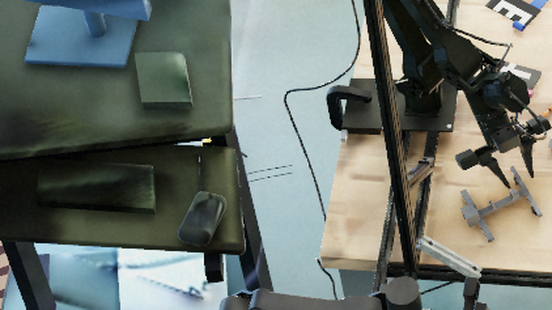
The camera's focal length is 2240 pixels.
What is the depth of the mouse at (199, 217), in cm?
420.0
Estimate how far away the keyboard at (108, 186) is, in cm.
436.4
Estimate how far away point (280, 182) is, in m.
5.219
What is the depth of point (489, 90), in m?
4.007
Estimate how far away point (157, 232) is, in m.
4.136
